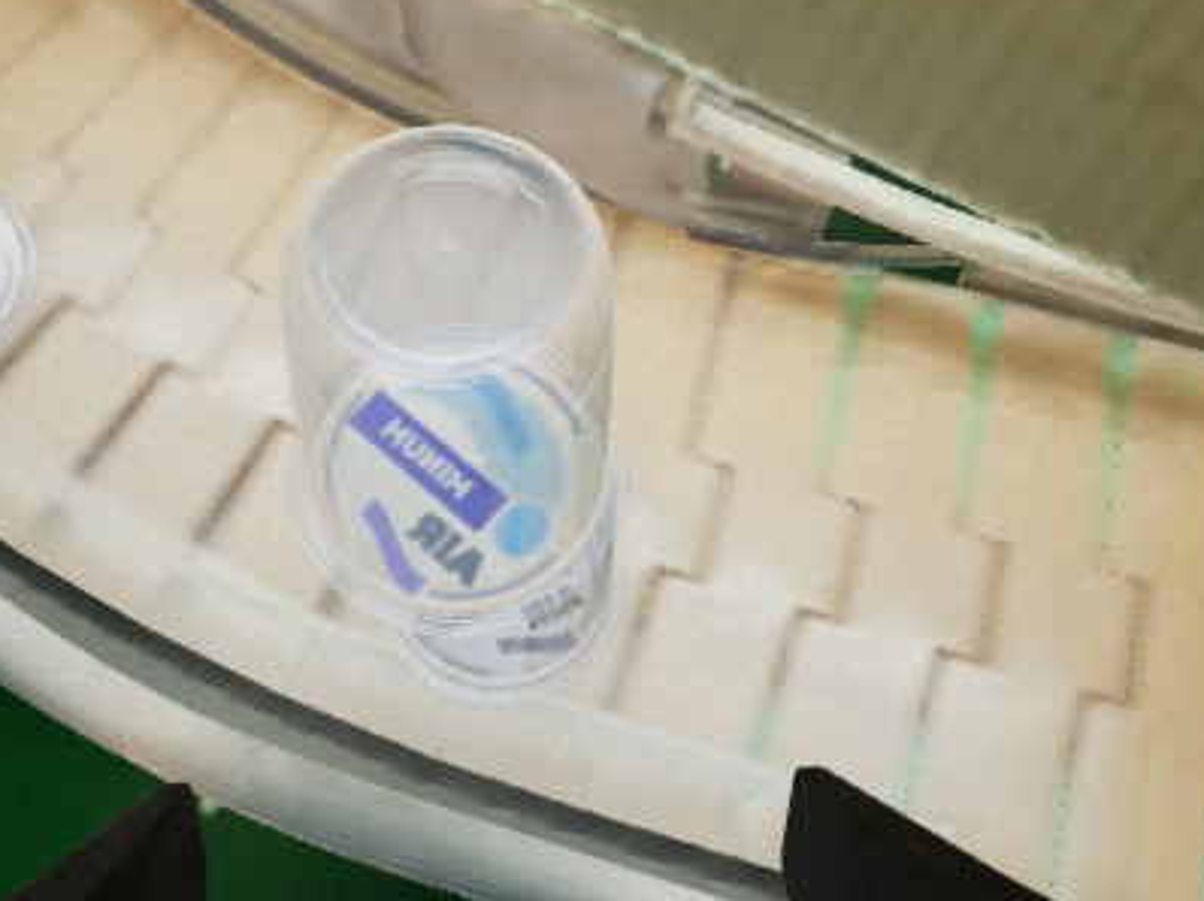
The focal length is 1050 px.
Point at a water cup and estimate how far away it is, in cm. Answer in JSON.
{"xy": [452, 267], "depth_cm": 14.2}
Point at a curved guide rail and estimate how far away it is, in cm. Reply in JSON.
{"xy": [110, 705], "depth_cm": 22.5}
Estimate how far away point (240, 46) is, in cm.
33.8
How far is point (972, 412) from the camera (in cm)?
30.0
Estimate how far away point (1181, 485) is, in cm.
29.4
